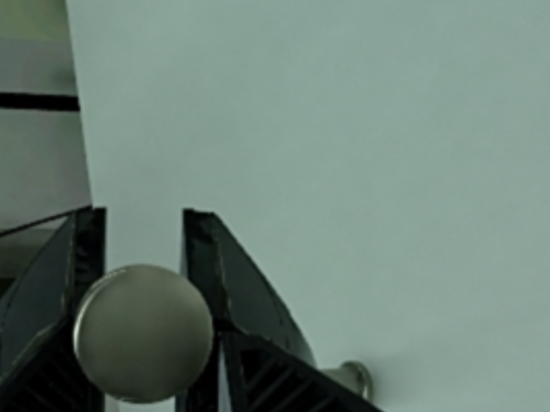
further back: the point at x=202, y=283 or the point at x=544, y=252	the point at x=544, y=252
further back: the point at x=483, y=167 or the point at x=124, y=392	the point at x=483, y=167
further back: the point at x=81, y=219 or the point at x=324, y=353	the point at x=324, y=353
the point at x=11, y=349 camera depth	6.8 in
